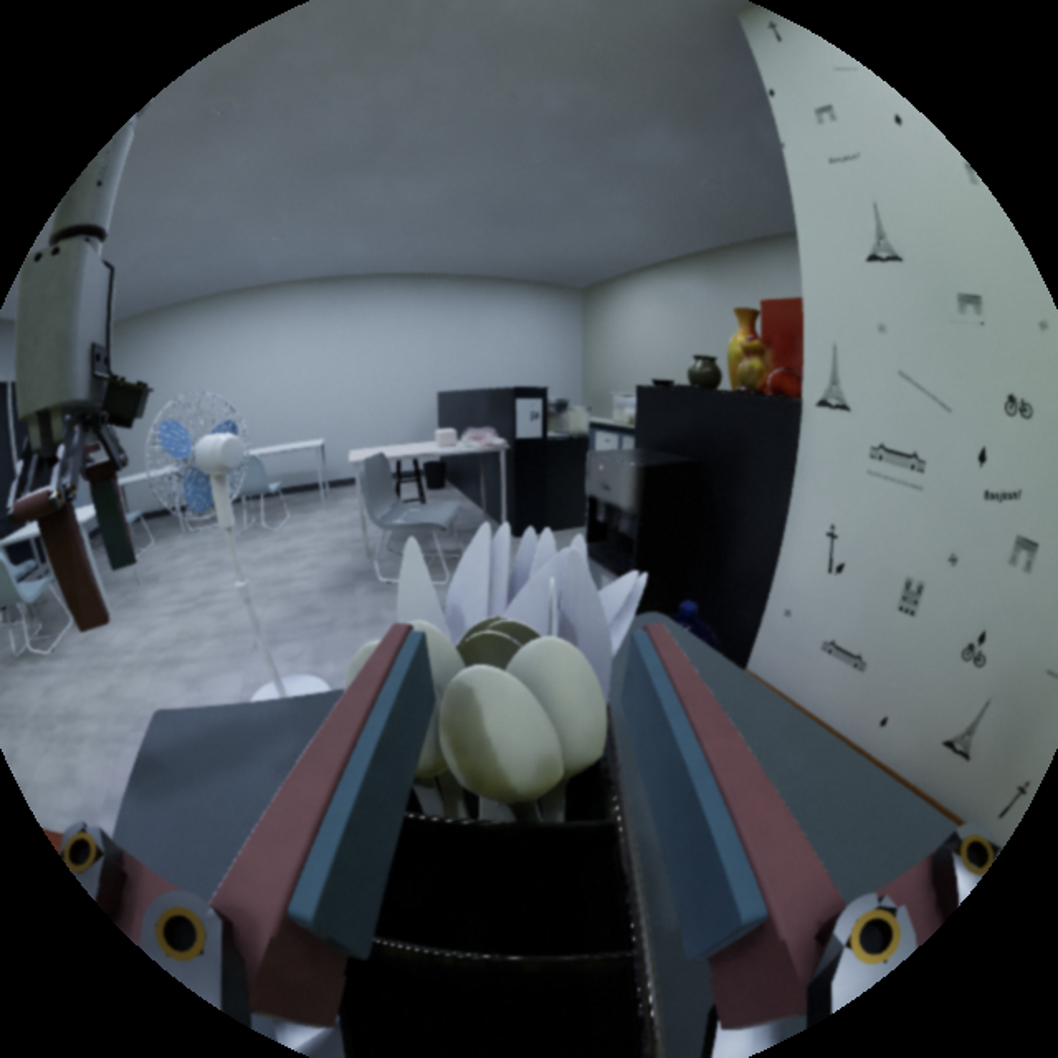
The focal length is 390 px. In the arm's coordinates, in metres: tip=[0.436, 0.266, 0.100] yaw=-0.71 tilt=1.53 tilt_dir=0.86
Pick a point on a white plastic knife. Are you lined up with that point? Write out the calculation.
White plastic knife: at (498, 584)
Where the gripper would land if lowered vertically: (528, 759)
Offset right in the picture ≈ -0.013 m
Offset up in the picture ≈ 0.083 m
Picture right, in the arm's axes = (cos(yaw), sin(yaw)) = (cos(-0.71), sin(-0.71)) = (0.758, -0.652)
Picture up, in the arm's axes = (-sin(yaw), cos(yaw)) = (0.652, 0.758)
Move = offset right × picture right + offset up × picture up = -0.013 × (0.758, -0.652) + 0.083 × (0.652, 0.758) = (0.044, 0.071) m
Target = tip + move = (0.436, 0.266) + (0.044, 0.071) = (0.480, 0.337) m
Distance to move = √(0.044² + 0.071²) = 0.084 m
Lined up (within 0.02 m)? 0.084 ≥ 0.02, so no
